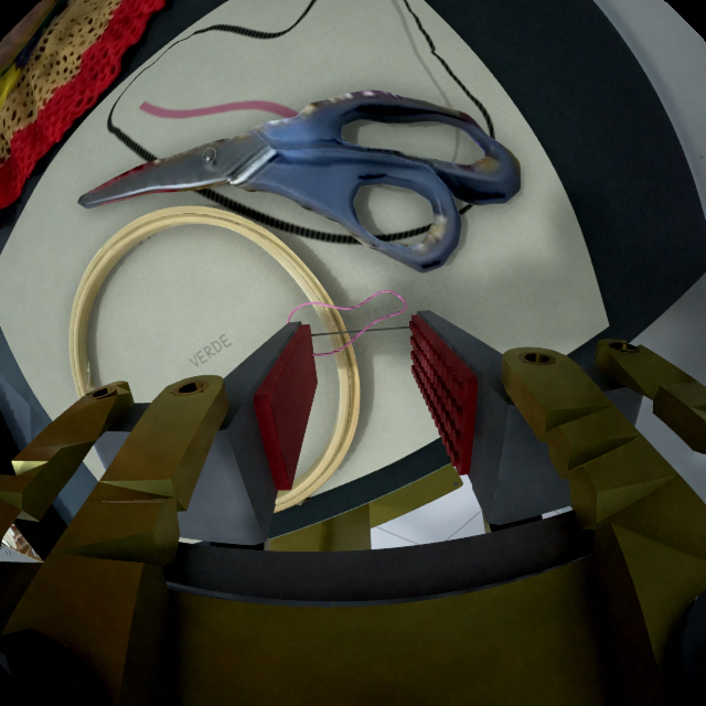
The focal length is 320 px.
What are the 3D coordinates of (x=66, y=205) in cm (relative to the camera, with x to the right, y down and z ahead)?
(-15.1, -7.8, 11.1)

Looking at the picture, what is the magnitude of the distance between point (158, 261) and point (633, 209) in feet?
0.773

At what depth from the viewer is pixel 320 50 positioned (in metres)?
0.094

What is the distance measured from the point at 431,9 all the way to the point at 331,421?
0.203 meters

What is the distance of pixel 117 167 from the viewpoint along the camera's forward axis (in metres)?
0.107

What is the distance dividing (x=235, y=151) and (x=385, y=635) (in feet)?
0.453

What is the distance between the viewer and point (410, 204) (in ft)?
0.380

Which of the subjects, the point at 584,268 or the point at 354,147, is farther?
the point at 584,268

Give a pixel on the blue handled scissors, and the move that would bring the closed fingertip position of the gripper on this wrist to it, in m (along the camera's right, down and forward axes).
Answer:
[291,152], offset (-0.025, -0.072, -0.006)

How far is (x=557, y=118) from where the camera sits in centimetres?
10.2

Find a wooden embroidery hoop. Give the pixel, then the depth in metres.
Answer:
(85, 382), 0.132 metres

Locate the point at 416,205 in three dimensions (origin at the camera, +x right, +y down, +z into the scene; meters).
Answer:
(0.025, -0.057, 0.116)

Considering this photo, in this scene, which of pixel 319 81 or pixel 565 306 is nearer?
pixel 319 81

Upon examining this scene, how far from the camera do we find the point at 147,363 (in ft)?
0.449

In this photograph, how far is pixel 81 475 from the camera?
0.548 ft

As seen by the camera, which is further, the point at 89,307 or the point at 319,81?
the point at 89,307

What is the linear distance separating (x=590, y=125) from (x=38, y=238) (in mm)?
302

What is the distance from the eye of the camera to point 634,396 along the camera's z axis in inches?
1.54

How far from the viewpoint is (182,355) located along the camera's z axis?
136 millimetres
